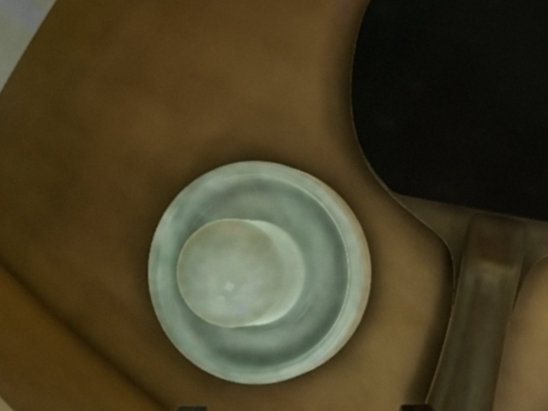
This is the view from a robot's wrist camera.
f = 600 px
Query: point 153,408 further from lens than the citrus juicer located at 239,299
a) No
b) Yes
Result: b
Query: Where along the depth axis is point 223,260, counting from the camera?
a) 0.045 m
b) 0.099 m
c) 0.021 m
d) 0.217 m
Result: d
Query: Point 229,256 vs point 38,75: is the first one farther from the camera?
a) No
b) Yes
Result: a
